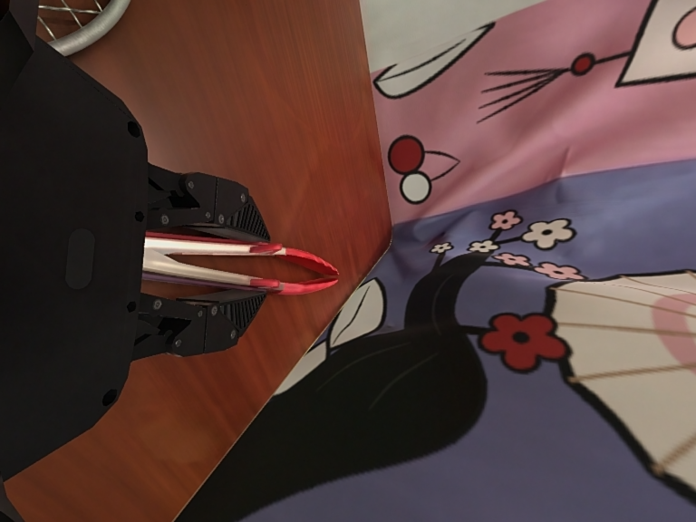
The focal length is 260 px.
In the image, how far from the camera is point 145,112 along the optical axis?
159mm

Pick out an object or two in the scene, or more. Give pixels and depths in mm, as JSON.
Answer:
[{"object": "round wire grill", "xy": [106, 15], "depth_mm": 130}]

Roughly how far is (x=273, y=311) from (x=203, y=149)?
5.93 inches

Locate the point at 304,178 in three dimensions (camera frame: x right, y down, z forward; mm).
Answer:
(-49, -93, 290)

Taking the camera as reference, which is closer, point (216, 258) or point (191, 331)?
point (191, 331)

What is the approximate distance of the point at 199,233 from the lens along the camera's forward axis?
0.190 meters

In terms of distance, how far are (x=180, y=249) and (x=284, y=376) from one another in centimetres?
17.4

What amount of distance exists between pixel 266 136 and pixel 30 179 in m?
0.221

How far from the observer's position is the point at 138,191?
0.069 metres

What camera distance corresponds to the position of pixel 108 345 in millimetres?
63

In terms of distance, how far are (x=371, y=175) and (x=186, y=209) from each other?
373 millimetres

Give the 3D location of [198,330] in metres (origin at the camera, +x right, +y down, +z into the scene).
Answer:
(-0.071, 0.033, 0.121)

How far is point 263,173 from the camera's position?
240 mm

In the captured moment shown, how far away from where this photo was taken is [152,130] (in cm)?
16.3

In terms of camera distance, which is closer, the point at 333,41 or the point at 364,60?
the point at 333,41

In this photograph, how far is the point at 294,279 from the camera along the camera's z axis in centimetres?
28.1

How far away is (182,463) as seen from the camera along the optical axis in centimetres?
18.4

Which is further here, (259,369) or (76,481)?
(259,369)
